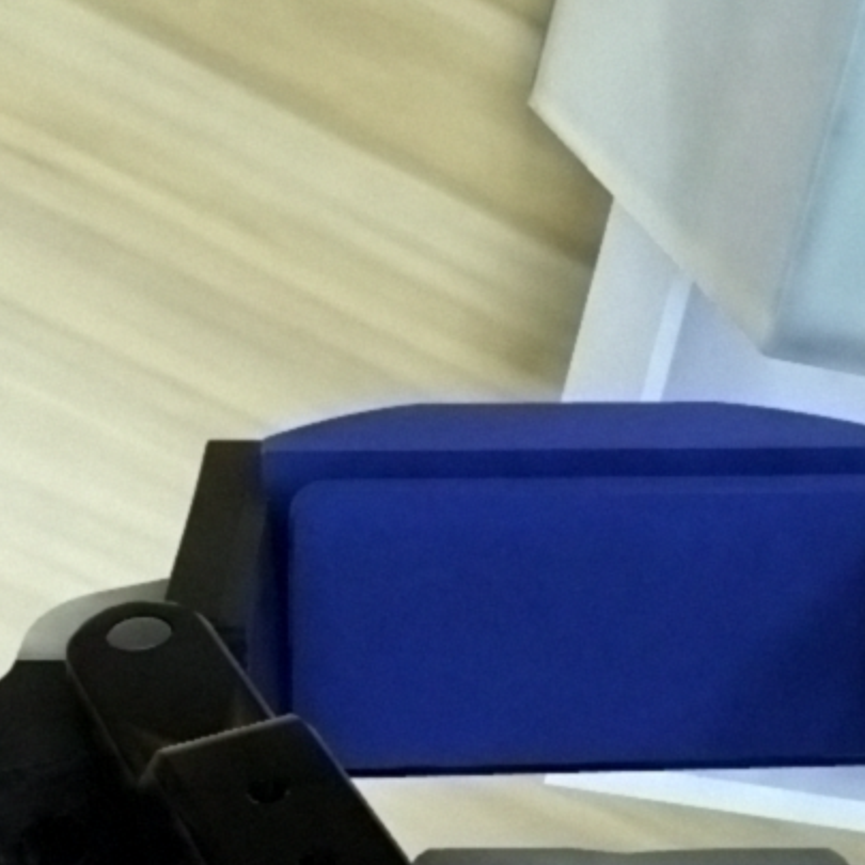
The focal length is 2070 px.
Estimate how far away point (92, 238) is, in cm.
38.9
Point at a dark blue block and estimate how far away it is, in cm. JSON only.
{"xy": [592, 641], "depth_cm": 19.5}
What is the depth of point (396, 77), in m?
0.391
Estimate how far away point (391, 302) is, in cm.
40.1
